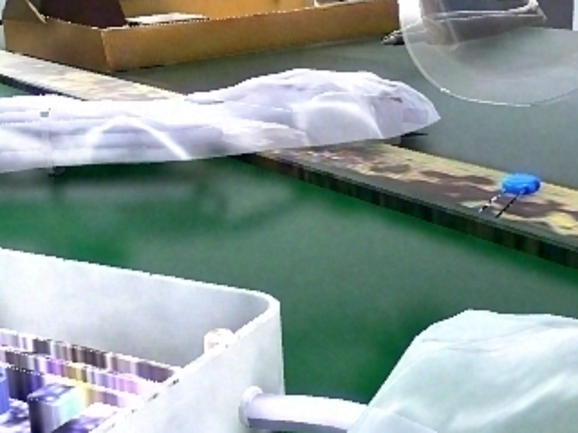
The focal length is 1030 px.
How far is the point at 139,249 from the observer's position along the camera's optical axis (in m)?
0.33

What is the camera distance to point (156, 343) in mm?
224

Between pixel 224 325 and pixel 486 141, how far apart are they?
0.23 m

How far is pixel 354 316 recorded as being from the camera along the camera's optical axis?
0.27 metres

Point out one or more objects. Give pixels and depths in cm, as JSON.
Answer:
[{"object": "brown cardboard tray", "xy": [248, 26], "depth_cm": 69.7}]

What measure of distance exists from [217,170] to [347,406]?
9.80 inches

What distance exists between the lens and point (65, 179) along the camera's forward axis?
0.42 metres

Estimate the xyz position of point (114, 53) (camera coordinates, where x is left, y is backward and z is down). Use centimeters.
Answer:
(11.0, -64.4, -10.3)

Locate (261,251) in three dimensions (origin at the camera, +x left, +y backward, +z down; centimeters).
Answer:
(0.9, -31.8, 1.1)

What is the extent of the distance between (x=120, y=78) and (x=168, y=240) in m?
0.32

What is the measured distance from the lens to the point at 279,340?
0.20 meters

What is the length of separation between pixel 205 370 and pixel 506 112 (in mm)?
324

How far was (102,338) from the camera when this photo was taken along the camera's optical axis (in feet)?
0.76

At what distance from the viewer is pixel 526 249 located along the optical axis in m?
0.30

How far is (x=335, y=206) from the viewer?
1.182ft
